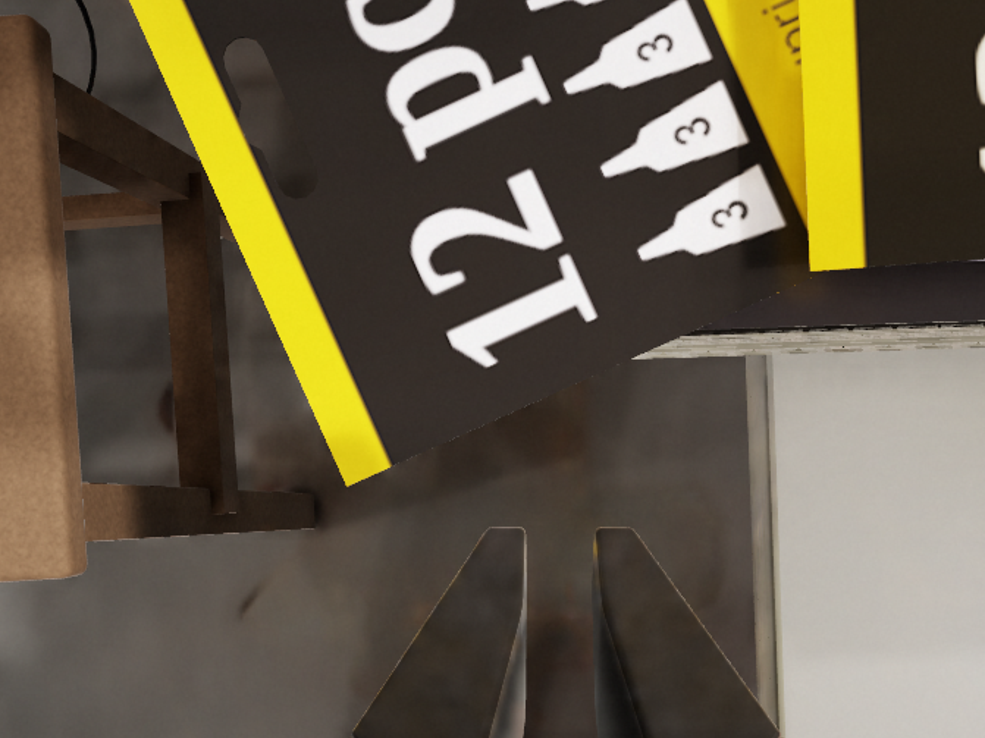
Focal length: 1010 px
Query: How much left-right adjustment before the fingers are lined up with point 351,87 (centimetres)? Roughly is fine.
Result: 3 centimetres to the left
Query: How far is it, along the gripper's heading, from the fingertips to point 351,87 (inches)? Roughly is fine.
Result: About 3 inches
